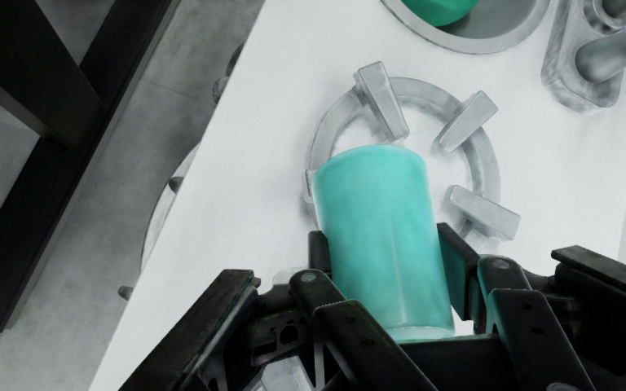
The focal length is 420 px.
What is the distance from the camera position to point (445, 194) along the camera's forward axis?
0.258 m

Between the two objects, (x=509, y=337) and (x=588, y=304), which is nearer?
(x=509, y=337)

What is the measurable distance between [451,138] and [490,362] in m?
0.190

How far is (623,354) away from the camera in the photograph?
0.114 m

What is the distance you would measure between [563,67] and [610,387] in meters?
0.286

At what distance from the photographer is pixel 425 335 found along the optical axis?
141 mm

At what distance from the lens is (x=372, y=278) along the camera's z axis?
13.6cm

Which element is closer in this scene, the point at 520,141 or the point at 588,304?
the point at 588,304

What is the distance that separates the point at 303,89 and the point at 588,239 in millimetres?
230

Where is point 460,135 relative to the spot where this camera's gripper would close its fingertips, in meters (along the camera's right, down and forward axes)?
(0.065, -0.058, 0.088)

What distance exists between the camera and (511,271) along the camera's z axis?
0.395 ft

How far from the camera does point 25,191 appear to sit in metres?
0.583

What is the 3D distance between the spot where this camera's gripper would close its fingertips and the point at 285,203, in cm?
9.1

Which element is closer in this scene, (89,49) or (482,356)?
(482,356)

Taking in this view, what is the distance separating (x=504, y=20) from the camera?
34.5 centimetres

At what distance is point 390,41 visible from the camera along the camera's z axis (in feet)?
0.941

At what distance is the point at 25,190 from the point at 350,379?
0.645 m

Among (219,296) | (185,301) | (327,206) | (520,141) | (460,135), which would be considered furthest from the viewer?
(520,141)

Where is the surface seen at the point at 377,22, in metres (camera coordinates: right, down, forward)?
(0.044, -0.118, 0.287)

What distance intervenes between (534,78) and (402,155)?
8.46 inches

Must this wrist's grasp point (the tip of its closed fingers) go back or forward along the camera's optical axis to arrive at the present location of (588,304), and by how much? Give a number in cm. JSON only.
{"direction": "back", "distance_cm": 5.4}

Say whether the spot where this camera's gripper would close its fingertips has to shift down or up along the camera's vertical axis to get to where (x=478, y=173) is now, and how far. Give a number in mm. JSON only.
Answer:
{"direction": "up", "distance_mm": 36}

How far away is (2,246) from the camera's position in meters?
0.566

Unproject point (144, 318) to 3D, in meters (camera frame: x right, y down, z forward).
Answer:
(-0.088, 0.065, 0.221)

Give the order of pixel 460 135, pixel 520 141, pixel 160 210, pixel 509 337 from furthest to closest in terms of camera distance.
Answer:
pixel 160 210, pixel 520 141, pixel 460 135, pixel 509 337

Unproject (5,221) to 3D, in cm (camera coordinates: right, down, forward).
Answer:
(-41.7, 3.6, 57.1)
